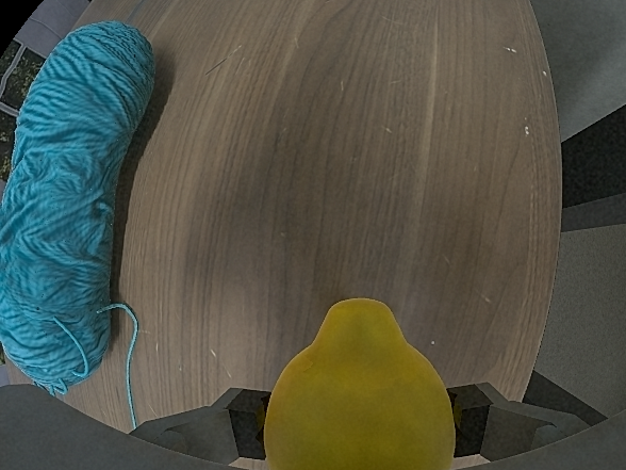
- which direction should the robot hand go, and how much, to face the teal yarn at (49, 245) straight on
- Left by 18.5 cm; up by 5.9 cm
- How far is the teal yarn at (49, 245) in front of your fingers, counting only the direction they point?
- Approximately 0.7 cm
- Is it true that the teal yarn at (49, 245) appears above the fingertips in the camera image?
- Yes
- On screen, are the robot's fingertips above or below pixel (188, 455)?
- Above
